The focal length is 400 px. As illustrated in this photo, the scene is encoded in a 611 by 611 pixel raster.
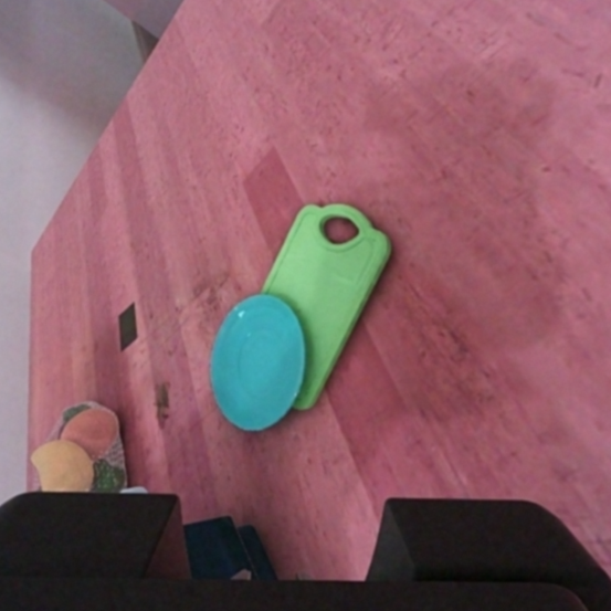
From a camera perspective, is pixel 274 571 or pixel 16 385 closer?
pixel 274 571

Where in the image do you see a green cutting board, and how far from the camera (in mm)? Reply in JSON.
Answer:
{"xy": [320, 274], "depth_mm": 280}

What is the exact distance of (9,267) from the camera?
33.78 inches

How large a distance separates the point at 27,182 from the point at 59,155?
8.00 inches

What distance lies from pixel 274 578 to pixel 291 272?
0.205 m

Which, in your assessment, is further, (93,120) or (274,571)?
(93,120)

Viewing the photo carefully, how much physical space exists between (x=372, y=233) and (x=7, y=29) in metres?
1.839

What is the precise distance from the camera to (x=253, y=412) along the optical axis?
0.291 meters

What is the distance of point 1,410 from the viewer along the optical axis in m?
0.694

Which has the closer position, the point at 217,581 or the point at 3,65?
the point at 217,581

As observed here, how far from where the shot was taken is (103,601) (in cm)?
3.2

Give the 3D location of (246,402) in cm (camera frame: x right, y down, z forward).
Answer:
(-4.4, 7.3, 29.9)

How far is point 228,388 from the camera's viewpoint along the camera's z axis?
313 mm

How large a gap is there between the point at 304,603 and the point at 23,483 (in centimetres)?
83.2

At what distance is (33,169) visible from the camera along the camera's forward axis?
42.35 inches

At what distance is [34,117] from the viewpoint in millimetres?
1203

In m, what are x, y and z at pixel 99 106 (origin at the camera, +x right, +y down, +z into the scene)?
(-0.809, -0.783, 1.514)

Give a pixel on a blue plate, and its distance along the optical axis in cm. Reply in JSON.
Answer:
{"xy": [264, 368], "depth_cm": 29.5}

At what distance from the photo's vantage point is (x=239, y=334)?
318mm
